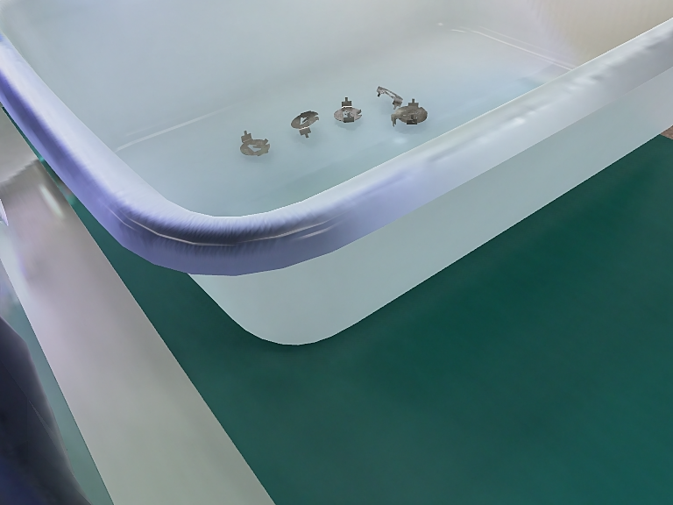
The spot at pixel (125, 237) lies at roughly 7 inches from the camera.
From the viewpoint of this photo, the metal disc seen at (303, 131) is 15 inches away.
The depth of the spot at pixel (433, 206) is 9 inches.
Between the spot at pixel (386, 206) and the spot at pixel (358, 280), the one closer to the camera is the spot at pixel (386, 206).
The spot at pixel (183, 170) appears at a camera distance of 14 inches.
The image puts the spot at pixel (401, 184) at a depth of 7 inches.
